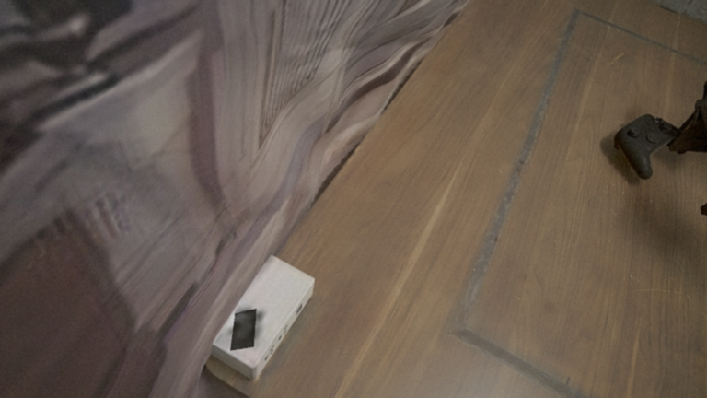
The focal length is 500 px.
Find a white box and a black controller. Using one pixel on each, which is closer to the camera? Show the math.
White box: pixel (233, 344), depth ≈ 58.0 cm
Black controller: pixel (655, 133), depth ≈ 93.1 cm
Compare the depths: 58.0 < 93.1
Closer to the camera: white box
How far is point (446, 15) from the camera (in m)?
0.879
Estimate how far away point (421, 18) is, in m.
0.734
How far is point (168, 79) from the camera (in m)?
0.287
